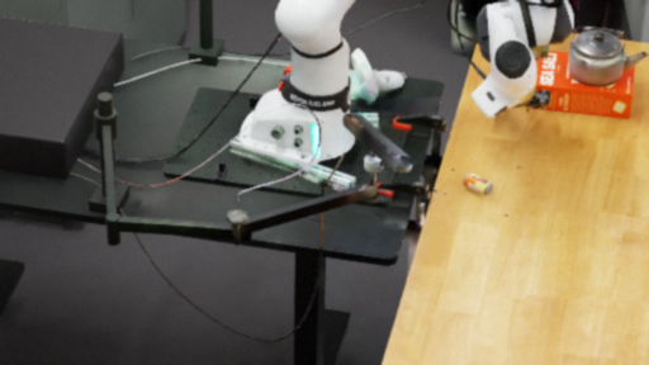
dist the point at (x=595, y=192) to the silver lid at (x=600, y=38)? Roughly 1.1 ft.
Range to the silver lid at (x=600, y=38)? Roughly 13.8 ft.
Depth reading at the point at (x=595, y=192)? Roughly 13.3 ft.
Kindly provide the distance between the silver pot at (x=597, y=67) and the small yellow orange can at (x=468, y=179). Roughly 1.3 ft.
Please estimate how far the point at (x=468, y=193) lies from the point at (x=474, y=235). Roughly 0.4 ft.
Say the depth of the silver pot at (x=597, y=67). Roughly 13.8 ft.
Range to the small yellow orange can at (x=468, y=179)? Roughly 13.3 ft.
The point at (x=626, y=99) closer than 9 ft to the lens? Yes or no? No.
